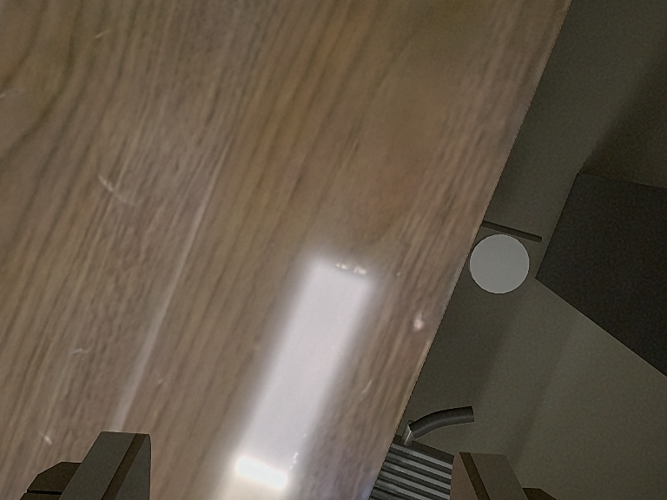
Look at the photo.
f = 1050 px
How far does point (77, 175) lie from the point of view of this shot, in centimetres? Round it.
approximately 43 centimetres

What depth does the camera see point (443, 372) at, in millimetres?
approximately 1328 millimetres

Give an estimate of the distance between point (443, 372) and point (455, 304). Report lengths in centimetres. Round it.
approximately 9 centimetres

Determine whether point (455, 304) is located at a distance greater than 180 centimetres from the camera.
no

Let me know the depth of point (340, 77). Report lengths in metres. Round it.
approximately 0.43 metres

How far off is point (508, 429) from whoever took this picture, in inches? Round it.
approximately 53 inches

